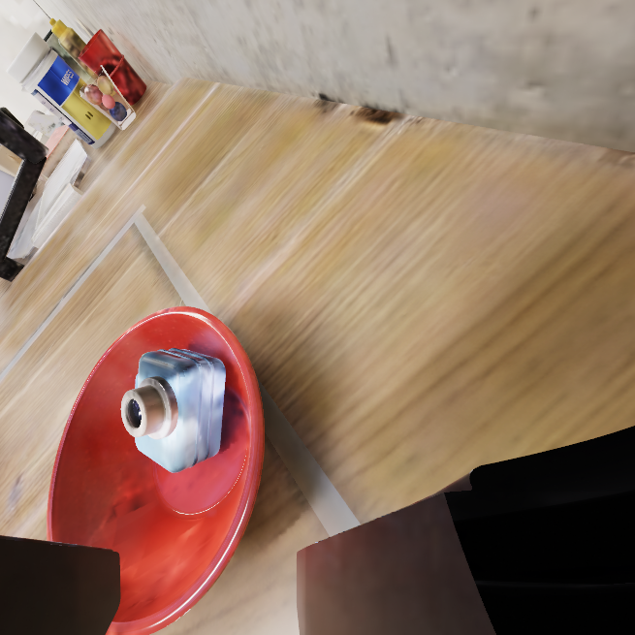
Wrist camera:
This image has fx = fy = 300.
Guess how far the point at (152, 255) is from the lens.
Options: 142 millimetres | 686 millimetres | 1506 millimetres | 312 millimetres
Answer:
312 millimetres
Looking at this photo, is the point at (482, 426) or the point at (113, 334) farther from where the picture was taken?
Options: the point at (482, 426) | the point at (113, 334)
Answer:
the point at (113, 334)
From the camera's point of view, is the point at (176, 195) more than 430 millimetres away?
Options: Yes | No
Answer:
No
